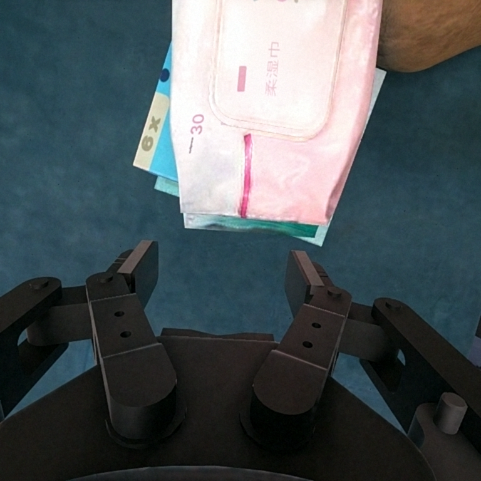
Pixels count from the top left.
Straight-line range from the fingertips to point x=146, y=189: 25.9 centimeters.
The lateral and vertical move bringing the gripper in line with point x=150, y=36 is 8.7 centimeters to the left and 15.3 centimeters up.
The remaining forward travel before the fingers are even with point x=150, y=36 is 28.4 centimeters.
The forward offset of point x=278, y=245 from the gripper's fingertips along the gripper's axis is 22.1 centimeters.
Measured against the claw, point x=278, y=245 lies right.
